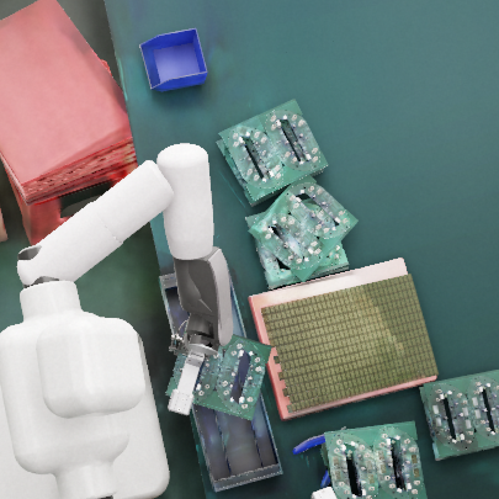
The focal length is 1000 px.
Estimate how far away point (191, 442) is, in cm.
296.8
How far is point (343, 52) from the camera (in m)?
2.38
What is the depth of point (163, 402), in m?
2.97
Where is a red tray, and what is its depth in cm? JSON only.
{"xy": [33, 104], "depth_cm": 250.3}
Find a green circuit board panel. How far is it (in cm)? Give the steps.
Pixel: (231, 356)
Edges: (220, 411), (243, 336)
Apparent size = √((243 - 220)² + (411 - 336)²) = 78 px
True size ≈ 17.2 cm
Depth = focal length × true size / apparent size = 1000 × 17.2 / 78 = 220.5 cm
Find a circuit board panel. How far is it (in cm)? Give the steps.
Pixel: (304, 134)
Edges: (237, 166), (310, 130)
Apparent size = √((310 - 237)² + (166 - 130)²) = 81 px
True size ≈ 19.1 cm
Depth = focal length × true size / apparent size = 1000 × 19.1 / 81 = 235.8 cm
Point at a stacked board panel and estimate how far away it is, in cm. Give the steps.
Pixel: (378, 440)
Edges: (330, 473), (420, 460)
Apparent size = √((420 - 330)² + (473 - 460)²) = 91 px
True size ≈ 19.2 cm
Depth = focal length × true size / apparent size = 1000 × 19.2 / 91 = 211.0 cm
